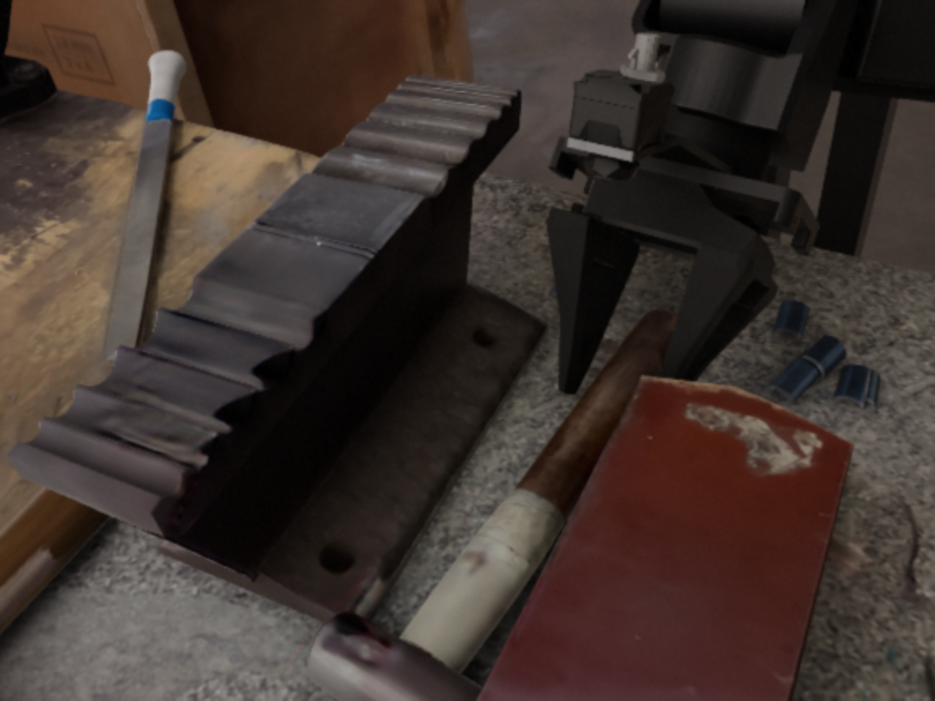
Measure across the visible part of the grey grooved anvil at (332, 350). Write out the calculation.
Real size ~ 13.7 cm
Endpoints: (230, 241), (455, 481)
Size in pixels = sqrt((455 - 230)**2 + (481 - 241)**2) = 329 px
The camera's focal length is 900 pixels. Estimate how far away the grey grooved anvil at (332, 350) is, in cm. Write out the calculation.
Depth = focal length * real size / size in pixels = 900 * 13.7 / 329 = 37.5 cm
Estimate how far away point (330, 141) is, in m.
2.00
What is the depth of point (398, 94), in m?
0.41
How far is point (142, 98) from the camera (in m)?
1.50
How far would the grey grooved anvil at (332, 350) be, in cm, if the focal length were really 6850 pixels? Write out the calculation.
Depth = focal length * real size / size in pixels = 6850 * 13.7 / 329 = 285.2 cm
